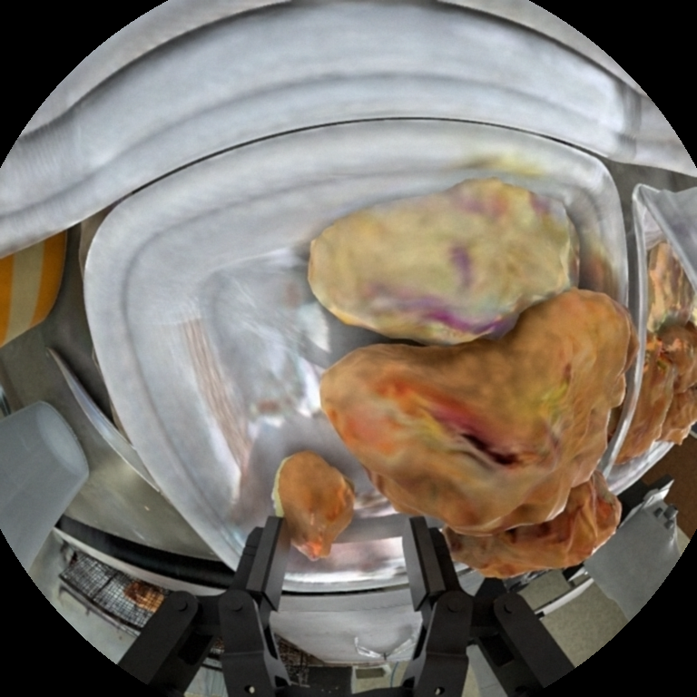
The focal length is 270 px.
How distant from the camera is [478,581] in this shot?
19.9 cm

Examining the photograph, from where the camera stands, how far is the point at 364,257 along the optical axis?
6.8 cm

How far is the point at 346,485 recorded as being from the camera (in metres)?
0.107

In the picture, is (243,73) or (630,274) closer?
(243,73)

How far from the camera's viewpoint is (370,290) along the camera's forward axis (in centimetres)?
7.1

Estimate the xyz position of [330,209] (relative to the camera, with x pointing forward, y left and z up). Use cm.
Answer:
(6.3, 0.5, 3.6)

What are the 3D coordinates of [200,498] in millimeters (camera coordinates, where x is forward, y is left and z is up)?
(82, 57, -58)

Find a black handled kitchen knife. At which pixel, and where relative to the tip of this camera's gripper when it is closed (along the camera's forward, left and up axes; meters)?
(117, 439), offset (0.019, 0.136, 0.025)

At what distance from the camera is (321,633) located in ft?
0.787

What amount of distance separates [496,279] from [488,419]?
3.7 cm

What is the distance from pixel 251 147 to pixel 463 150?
2.00 inches

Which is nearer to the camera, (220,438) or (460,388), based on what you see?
(460,388)

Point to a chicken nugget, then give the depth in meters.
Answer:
[308, 500], 0.094 meters

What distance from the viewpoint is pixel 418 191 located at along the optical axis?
0.061 meters

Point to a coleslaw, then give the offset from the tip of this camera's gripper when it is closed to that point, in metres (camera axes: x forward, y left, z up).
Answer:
[483,246], offset (-0.030, -0.037, 0.106)

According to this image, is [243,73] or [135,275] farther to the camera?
[135,275]

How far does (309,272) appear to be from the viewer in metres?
0.084

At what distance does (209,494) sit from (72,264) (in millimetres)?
146

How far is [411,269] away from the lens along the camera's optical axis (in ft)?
0.214

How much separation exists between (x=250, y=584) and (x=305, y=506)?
0.125 ft
